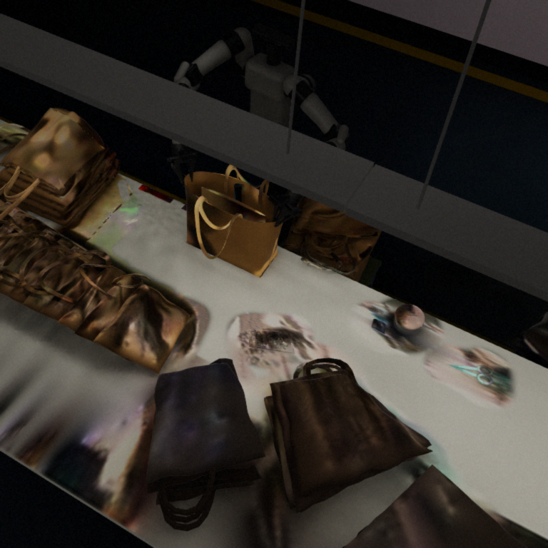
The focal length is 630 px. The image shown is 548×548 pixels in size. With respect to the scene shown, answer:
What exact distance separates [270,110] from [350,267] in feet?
2.448

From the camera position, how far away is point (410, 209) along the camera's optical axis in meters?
1.420

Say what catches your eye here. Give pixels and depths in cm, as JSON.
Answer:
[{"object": "tan bag", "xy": [212, 223], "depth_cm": 230.0}, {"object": "scissors", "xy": [491, 382], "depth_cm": 222.8}, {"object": "dark brown bag", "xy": [357, 437], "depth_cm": 189.3}]

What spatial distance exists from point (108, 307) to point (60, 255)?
31.0 cm

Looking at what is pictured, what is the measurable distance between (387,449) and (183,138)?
1.074 metres

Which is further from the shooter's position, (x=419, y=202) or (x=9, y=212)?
(x=9, y=212)

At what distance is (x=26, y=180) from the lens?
2.505m

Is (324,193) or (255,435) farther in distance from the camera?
(255,435)

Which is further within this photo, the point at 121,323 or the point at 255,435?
the point at 121,323

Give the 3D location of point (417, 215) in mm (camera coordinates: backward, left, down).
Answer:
(-1410, -320, -131)

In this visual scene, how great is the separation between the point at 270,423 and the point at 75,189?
122.1 centimetres

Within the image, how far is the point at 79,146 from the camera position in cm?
256.8

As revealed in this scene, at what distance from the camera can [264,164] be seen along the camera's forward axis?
1.483 m

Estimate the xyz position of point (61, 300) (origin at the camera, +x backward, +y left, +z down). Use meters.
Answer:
(-2.175, 0.729, 0.092)

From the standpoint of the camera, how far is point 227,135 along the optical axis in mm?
1540

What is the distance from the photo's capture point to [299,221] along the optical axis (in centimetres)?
275.7

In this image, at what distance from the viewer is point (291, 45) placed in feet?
8.004

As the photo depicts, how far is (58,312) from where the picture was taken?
2155mm
